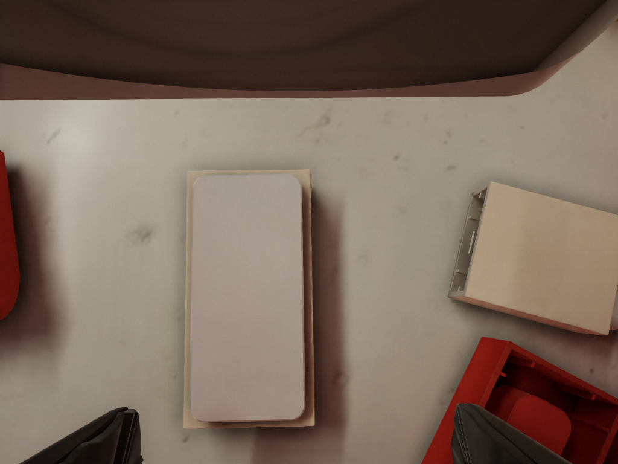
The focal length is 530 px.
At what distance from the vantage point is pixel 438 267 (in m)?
0.153

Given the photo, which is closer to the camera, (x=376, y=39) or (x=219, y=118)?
(x=376, y=39)

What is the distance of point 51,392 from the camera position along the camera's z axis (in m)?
0.146

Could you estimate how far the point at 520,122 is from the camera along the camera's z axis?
0.524 feet

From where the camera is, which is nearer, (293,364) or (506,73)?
(506,73)

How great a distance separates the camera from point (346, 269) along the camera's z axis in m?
0.153

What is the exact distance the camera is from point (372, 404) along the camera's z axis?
14.8 cm

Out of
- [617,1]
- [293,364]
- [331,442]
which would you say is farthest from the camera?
[331,442]

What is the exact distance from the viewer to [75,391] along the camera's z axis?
147mm

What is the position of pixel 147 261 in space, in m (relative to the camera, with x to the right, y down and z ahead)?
(-0.046, 0.008, 0.152)

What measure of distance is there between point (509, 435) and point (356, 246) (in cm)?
7.9

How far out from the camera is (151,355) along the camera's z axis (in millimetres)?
148

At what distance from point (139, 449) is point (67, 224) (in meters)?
0.077

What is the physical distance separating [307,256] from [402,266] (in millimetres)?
34

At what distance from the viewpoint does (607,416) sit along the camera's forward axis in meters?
0.129

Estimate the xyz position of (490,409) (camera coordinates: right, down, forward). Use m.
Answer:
(0.047, 0.046, 0.138)

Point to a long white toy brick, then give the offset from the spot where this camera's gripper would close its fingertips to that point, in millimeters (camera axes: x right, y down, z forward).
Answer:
[233, 348], offset (-16, -11, 23)

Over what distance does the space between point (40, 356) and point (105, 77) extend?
0.150 m
